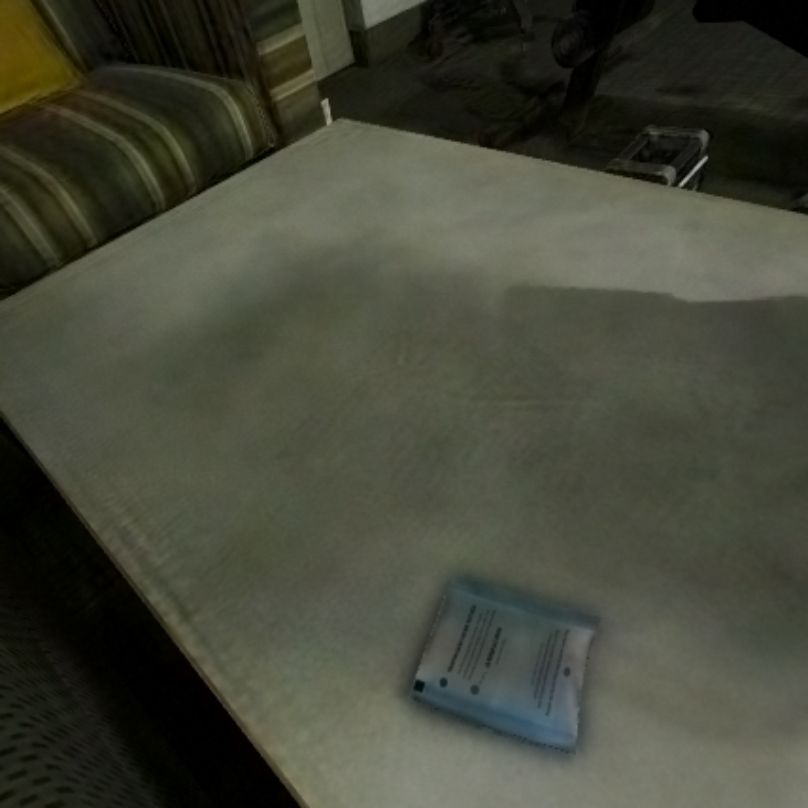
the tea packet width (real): 73 mm
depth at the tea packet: 263 mm
